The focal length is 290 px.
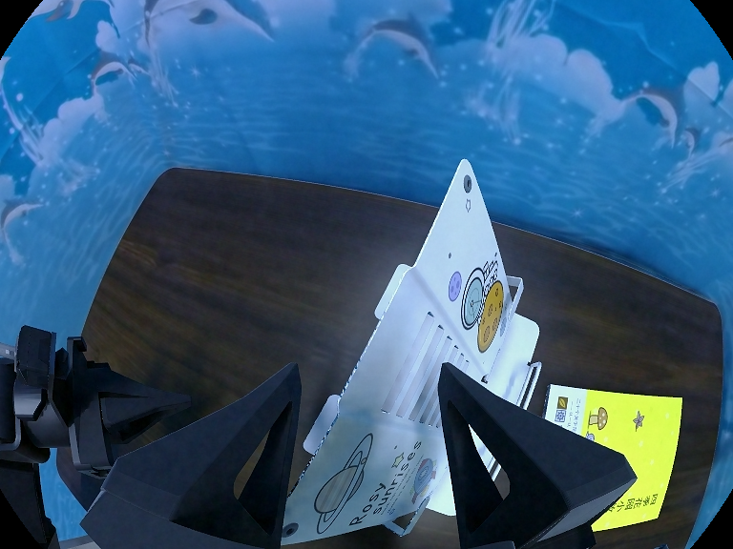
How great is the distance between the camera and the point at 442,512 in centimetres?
20.0

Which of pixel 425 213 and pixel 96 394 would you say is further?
pixel 425 213

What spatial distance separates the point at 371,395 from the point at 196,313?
0.271 metres

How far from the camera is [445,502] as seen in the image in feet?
0.668

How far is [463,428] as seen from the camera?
8.8 centimetres

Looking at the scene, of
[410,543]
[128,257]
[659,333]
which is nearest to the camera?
[410,543]

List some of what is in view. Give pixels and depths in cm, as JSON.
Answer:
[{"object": "book stand", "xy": [392, 477], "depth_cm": 14.0}]

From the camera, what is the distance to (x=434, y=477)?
19.6cm

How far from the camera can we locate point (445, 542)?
0.186 meters

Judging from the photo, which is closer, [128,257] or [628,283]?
[628,283]

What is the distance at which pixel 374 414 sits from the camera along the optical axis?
0.381 ft

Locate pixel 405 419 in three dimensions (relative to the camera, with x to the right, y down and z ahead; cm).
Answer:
(2.0, 7.6, 13.9)

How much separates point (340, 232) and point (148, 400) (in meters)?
0.250

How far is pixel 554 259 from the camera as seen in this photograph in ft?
0.941

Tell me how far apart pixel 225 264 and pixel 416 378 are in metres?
0.267

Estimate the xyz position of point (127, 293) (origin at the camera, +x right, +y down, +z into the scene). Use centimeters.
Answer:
(-33.7, 2.6, 31.6)

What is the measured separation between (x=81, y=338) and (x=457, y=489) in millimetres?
254

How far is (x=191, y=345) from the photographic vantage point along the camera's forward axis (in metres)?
0.282
